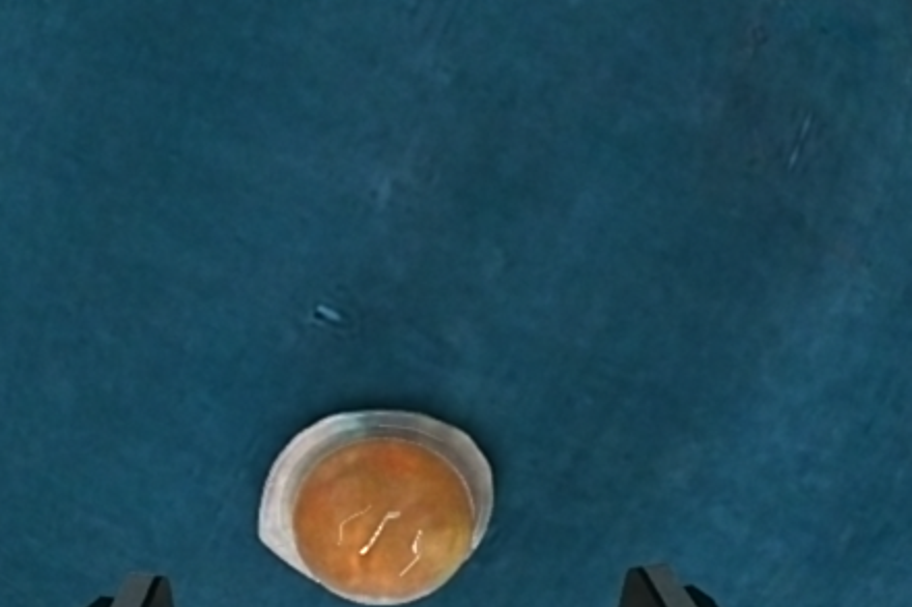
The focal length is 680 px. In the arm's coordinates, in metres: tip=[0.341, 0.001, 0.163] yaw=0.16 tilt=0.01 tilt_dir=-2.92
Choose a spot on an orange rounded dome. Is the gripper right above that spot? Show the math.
Orange rounded dome: pixel (330, 498)
Going straight down, the gripper lands at: (384, 356)
Offset right in the picture ~ -0.019 m
Offset up in the picture ~ -0.043 m
Picture right, in the arm's axes = (cos(yaw), sin(yaw)) = (cos(0.16), sin(0.16)) = (0.987, 0.159)
Picture up, in the arm's axes = (-sin(yaw), cos(yaw)) = (-0.159, 0.987)
Move = offset right * picture right + offset up * picture up = -0.019 * (0.987, 0.159) + (-0.043) * (-0.159, 0.987) = (-0.012, -0.045) m
Goal = tip + move = (0.341, 0.001) + (-0.012, -0.045) = (0.329, -0.044) m
Distance to move = sqrt((-0.012)**2 + (-0.045)**2) = 0.047 m
Lined up (within 0.02 m)? 0.047 >= 0.02, so no
